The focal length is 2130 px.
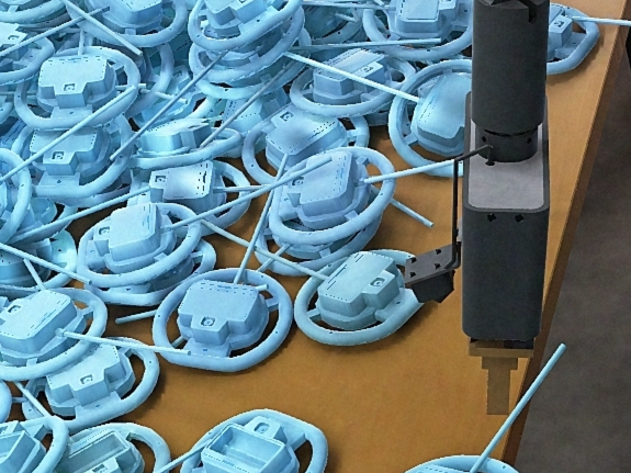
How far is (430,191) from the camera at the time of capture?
5.463 ft

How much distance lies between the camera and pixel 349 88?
1.726 meters

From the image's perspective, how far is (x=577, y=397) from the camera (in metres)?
2.601

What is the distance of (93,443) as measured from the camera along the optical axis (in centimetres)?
147.3

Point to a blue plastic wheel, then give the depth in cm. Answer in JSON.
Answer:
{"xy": [451, 19], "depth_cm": 177.6}

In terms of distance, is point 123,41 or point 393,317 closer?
point 393,317

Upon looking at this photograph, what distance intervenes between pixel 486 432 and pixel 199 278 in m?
0.293

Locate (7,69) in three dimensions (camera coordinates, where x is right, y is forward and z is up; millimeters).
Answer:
(-253, 1739, 137)

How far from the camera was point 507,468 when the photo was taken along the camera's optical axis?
1.363m

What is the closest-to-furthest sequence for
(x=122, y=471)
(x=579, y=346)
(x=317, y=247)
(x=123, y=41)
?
(x=122, y=471), (x=317, y=247), (x=123, y=41), (x=579, y=346)

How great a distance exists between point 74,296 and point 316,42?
1.128 feet

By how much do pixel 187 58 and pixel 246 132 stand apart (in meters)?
0.155

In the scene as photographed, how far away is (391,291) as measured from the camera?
1537 millimetres

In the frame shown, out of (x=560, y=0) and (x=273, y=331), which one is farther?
(x=560, y=0)

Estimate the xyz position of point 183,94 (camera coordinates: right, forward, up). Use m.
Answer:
(-0.107, 1.735, 0.116)

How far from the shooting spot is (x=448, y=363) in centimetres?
148.7

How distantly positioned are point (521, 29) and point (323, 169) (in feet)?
1.529

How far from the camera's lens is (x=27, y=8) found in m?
1.794
